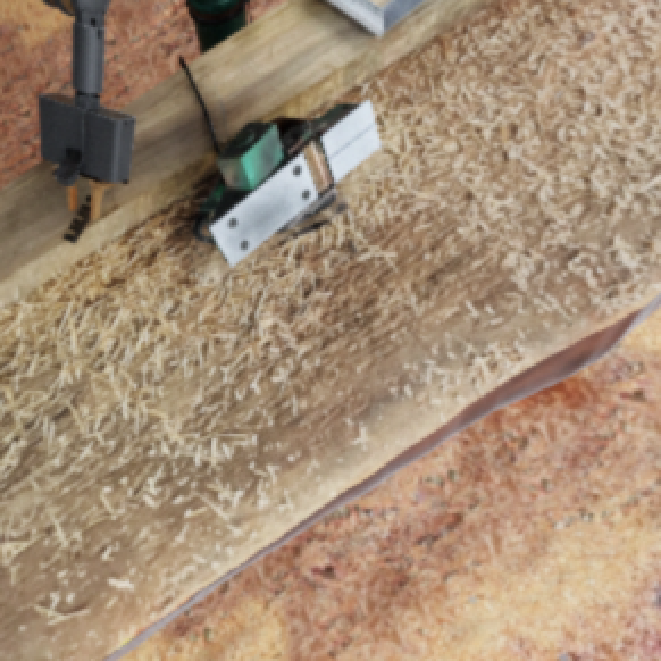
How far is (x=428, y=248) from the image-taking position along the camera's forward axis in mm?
854

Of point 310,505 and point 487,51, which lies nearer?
point 310,505

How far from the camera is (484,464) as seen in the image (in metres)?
1.560

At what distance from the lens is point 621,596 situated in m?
1.472

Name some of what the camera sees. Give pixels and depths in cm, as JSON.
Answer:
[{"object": "electric hand planer", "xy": [282, 196], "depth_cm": 76.4}]

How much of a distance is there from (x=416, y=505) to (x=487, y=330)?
0.849m

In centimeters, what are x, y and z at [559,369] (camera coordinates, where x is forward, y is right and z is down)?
(88.6, 32.0, 6.3)

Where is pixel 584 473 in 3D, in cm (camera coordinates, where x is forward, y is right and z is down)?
(156.8, 63.2, 39.0)

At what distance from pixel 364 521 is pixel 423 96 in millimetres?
1072

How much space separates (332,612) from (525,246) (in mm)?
1071

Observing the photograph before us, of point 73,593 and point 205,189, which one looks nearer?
point 73,593

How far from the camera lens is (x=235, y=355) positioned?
2.537ft

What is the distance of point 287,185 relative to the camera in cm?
76.0

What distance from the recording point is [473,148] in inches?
36.08

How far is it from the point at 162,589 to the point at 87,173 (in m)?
0.600

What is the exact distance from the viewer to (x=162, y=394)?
0.744 metres

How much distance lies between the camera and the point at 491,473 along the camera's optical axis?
5.094 feet
